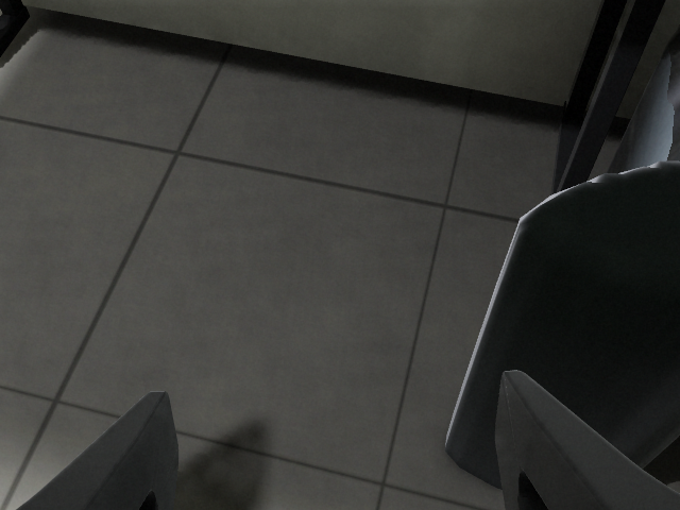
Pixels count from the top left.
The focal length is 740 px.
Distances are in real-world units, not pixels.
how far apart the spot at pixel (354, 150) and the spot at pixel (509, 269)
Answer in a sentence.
The distance from the spot at pixel (354, 150) to the spot at pixel (509, 269) is 68.6cm.

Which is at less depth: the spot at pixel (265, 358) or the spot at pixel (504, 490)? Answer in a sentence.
Checking the spot at pixel (265, 358) against the spot at pixel (504, 490), the one with less depth is the spot at pixel (504, 490).

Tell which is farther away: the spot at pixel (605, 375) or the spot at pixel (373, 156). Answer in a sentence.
From the camera's viewpoint, the farther of the spot at pixel (605, 375) and the spot at pixel (373, 156) is the spot at pixel (373, 156).

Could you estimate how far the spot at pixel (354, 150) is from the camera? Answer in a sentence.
In camera coordinates, the spot at pixel (354, 150) has a depth of 123.9cm.

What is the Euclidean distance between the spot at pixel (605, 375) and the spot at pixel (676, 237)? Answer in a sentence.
As the crow flies, the spot at pixel (605, 375) to the spot at pixel (676, 237) is 14.7cm.

